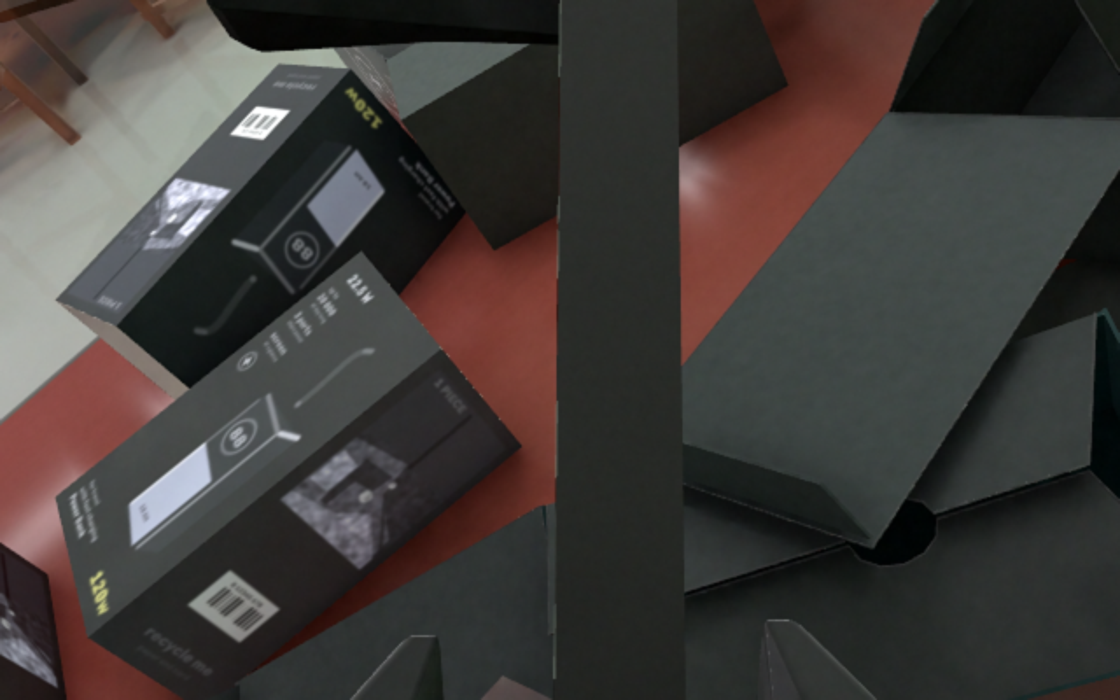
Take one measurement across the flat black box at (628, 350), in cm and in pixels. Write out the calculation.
Physical span ≈ 1.2 cm
Opposite edges: (556, 350), (680, 350)
Apparent span = 680 - 556 = 124 px
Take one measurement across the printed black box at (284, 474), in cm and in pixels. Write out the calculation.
Physical span ≈ 17.8 cm
Opposite edges: (87, 638), (440, 347)
Apparent span = √((440 - 87)² + (638 - 347)²) = 457 px
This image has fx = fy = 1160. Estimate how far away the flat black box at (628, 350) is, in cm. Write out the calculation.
Depth = focal length · physical span / apparent span = 1160 · 1.2 / 124 = 11.2 cm
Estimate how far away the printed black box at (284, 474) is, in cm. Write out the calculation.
Depth = focal length · physical span / apparent span = 1160 · 17.8 / 457 = 45.2 cm
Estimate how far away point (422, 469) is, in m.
0.491
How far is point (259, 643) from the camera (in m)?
0.494
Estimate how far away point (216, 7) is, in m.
0.219
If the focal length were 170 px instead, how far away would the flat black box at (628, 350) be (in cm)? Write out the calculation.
Depth = focal length · physical span / apparent span = 170 · 1.2 / 124 = 1.6 cm
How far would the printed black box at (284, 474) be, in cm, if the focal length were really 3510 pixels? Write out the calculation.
Depth = focal length · physical span / apparent span = 3510 · 17.8 / 457 = 136.7 cm
